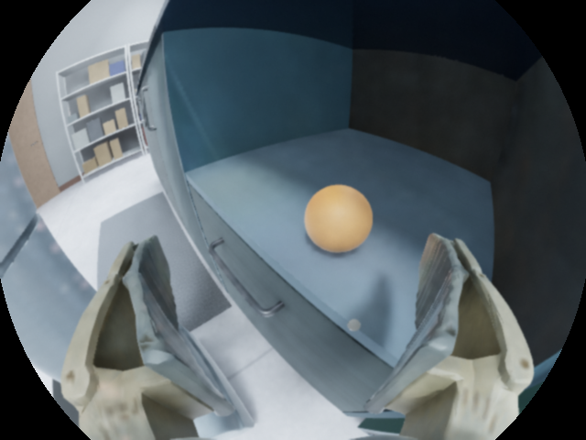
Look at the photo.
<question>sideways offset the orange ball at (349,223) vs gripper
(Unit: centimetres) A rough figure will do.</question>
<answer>Around 5 cm right.</answer>
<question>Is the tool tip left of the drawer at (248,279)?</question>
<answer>no</answer>
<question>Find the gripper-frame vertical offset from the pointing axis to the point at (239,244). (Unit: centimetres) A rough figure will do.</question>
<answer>Move the gripper 9 cm down.</answer>
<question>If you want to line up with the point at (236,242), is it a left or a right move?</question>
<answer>I'm going with left.</answer>
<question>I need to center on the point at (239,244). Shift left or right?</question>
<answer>The point at (239,244)? left.</answer>
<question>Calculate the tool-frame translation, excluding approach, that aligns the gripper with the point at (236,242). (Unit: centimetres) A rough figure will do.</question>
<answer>The gripper should go 8 cm left and 9 cm down.</answer>
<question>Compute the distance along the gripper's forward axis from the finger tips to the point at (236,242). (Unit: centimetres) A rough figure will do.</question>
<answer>The point at (236,242) is 15 cm ahead.</answer>
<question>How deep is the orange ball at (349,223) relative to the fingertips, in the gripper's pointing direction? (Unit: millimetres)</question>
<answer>59 mm forward.</answer>
